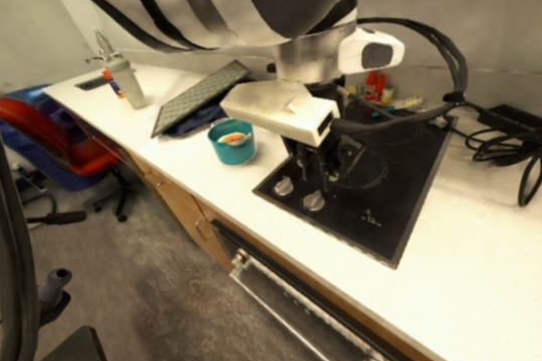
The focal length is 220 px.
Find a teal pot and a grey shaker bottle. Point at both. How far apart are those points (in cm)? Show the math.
Teal pot: at (236, 153), depth ≈ 53.2 cm
Grey shaker bottle: at (140, 100), depth ≈ 96.9 cm
Gap across the image ≈ 57.2 cm
Depth gap = 96.9 − 53.2 = 43.7 cm
Total distance = √(gap across the image² + depth gap²) = √(57.2² + 43.7²) = 72.0 cm
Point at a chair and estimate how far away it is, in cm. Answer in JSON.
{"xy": [57, 149], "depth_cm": 128.9}
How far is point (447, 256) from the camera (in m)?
0.326
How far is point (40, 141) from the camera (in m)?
1.244
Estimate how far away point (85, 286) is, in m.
1.347
